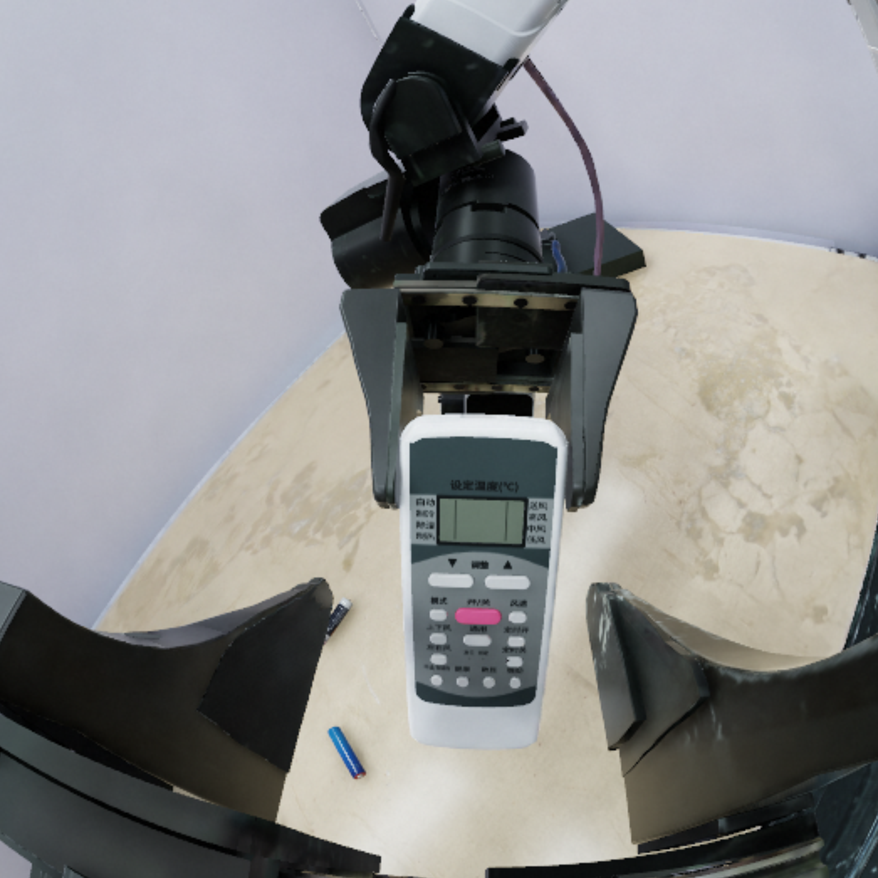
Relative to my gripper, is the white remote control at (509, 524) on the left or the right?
Right.

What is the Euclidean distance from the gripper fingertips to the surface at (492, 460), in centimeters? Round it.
4 centimeters.

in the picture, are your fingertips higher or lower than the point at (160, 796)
The fingertips are higher in the picture.

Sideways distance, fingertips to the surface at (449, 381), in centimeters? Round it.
Left: 1 centimeter.

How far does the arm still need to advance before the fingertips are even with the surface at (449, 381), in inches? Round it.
5 inches.

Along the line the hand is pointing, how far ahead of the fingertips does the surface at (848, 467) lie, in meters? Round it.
0.13 meters.

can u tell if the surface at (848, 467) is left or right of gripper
Right.

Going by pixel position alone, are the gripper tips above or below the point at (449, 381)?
In the camera image, the gripper tips are below the point at (449, 381).

